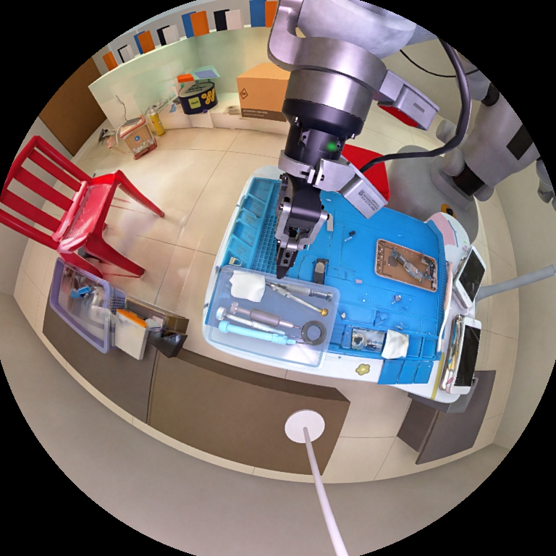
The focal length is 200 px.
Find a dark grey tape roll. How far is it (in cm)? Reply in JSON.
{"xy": [305, 328], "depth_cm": 28.5}
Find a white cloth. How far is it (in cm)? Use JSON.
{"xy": [244, 282], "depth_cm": 30.4}
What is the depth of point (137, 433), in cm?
55.0
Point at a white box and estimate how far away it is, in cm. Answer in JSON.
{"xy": [136, 342], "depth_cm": 49.2}
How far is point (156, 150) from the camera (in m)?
0.969
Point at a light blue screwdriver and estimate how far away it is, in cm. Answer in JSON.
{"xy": [259, 334], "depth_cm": 27.7}
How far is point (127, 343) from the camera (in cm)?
48.6
